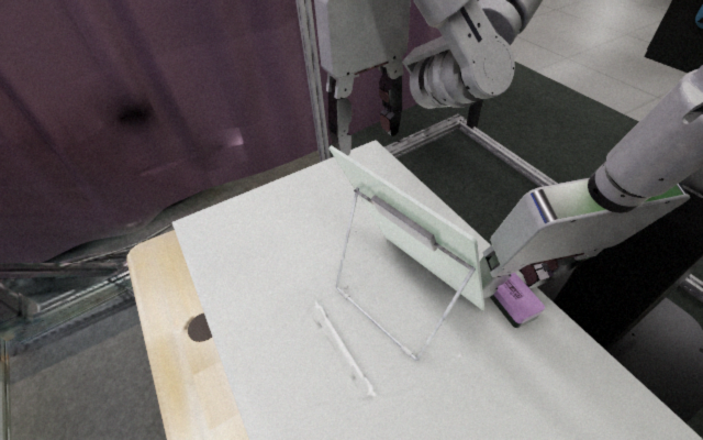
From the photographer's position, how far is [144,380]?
1204 millimetres

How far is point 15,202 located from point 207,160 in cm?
69.1

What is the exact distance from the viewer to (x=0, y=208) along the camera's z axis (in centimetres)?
136.2

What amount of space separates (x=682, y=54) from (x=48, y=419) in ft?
5.587

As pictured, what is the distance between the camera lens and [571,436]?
488 mm

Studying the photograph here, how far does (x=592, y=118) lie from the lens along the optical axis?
200.8cm

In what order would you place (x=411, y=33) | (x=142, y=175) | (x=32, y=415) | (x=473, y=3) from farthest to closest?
1. (x=411, y=33)
2. (x=142, y=175)
3. (x=32, y=415)
4. (x=473, y=3)

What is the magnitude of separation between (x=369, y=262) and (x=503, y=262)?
290mm

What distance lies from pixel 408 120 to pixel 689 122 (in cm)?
190.1

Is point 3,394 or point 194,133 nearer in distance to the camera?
point 3,394

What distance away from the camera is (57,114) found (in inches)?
48.69

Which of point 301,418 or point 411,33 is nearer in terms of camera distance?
point 301,418

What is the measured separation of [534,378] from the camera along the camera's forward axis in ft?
1.766

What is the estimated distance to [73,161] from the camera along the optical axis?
52.05 inches

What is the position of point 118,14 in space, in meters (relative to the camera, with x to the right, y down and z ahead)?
(-0.761, -0.668, 1.231)

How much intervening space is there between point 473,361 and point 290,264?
13.71 inches

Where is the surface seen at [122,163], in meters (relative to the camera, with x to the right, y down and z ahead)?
(-0.898, -0.222, 1.480)

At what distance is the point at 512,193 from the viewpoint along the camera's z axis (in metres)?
1.670

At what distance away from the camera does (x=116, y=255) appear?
1506mm

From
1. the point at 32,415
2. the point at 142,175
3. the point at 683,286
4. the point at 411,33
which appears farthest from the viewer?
the point at 411,33

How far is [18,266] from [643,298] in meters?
1.730

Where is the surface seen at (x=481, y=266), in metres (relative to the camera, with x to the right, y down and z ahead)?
(0.183, 0.066, 0.530)
